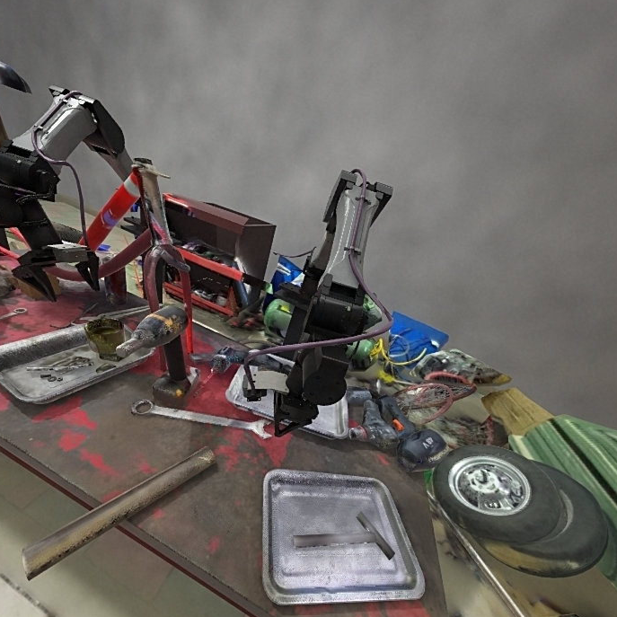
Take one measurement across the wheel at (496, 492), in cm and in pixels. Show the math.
Actual size ≈ 37.0 cm
Edges: (491, 539), (501, 447)
Size in the image = √((501 - 491)² + (539 - 447)²) = 93 px
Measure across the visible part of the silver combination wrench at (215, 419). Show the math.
Actual size ≈ 30.8 cm
Edges: (131, 404), (263, 428)
Size in the image = √((263 - 131)² + (428 - 404)²) = 134 px
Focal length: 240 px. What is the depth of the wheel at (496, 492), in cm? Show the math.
Distance = focal length × actual size / size in the image = 240 × 37.0 / 93 = 95.5 cm
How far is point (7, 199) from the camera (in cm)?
45.3
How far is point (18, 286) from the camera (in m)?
0.791
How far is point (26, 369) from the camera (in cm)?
56.2
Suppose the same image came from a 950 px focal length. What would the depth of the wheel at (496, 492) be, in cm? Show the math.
Distance = focal length × actual size / size in the image = 950 × 37.0 / 93 = 378.0 cm
